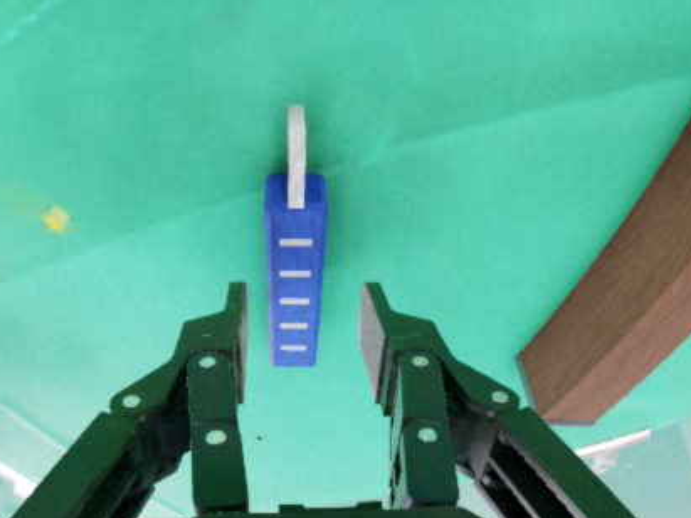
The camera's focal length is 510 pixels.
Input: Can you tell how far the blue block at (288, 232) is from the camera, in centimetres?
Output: Depth: 16.9 cm.
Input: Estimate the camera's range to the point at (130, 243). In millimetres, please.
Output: 192 mm from the camera.
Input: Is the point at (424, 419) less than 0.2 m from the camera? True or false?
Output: True
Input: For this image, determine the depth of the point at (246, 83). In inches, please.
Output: Looks like 6.0 in.
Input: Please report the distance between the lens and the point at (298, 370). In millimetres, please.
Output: Roughly 262 mm from the viewpoint.
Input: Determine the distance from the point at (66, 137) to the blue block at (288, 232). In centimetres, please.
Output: It's about 8.6 cm.
